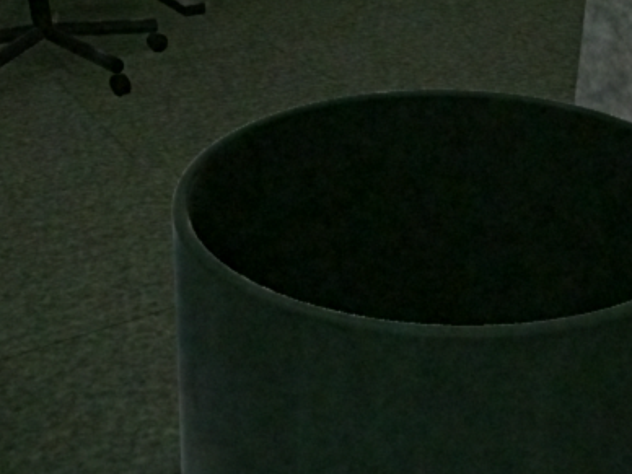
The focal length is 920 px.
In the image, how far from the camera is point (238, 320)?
0.151 meters

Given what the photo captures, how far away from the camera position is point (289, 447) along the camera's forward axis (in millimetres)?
153

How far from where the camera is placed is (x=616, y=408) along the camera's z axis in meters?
0.145

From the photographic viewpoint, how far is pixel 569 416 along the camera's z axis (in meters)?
0.142

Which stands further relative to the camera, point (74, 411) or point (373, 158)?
point (74, 411)

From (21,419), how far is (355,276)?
1071 mm

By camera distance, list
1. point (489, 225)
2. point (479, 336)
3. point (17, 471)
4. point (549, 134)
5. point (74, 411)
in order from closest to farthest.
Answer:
1. point (479, 336)
2. point (549, 134)
3. point (489, 225)
4. point (17, 471)
5. point (74, 411)

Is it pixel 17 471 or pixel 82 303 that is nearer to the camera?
pixel 17 471

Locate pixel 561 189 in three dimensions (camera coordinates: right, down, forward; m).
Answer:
(0.060, -0.012, 0.224)

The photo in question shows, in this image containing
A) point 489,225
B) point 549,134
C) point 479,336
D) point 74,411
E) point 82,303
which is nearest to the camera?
point 479,336

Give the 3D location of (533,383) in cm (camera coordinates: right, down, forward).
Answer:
(3.3, 2.2, 13.8)

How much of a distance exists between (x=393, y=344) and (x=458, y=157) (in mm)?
105

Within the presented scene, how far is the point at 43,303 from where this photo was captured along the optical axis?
57.84 inches

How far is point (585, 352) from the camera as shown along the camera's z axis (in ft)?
0.452

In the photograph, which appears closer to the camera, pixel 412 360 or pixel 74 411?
pixel 412 360

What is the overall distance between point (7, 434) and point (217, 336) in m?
1.129

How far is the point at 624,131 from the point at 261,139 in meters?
0.081

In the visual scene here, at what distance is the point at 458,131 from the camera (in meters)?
0.229

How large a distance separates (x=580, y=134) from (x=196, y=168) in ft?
0.295

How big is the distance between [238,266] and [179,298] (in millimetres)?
50

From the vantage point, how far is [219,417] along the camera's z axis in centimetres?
16.6

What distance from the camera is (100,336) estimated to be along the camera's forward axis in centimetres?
138.3

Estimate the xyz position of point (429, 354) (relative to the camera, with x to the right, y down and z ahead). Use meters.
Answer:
(0.017, 0.017, 0.136)
